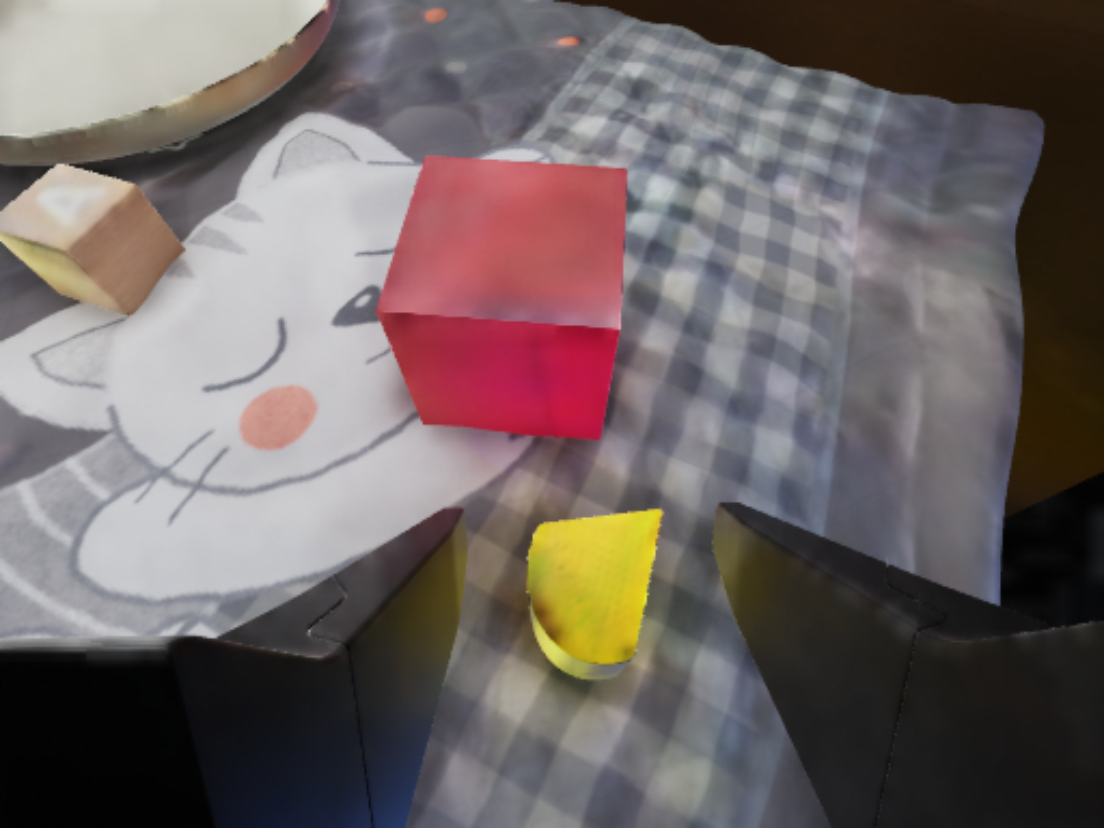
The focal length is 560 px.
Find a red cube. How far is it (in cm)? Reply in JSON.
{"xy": [507, 249], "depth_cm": 12.3}
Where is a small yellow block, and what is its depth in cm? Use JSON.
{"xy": [587, 606], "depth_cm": 10.5}
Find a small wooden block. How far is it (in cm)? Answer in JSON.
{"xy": [83, 255], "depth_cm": 15.7}
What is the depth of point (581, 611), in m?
0.105
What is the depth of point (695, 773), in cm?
11.8
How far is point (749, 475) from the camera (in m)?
0.149
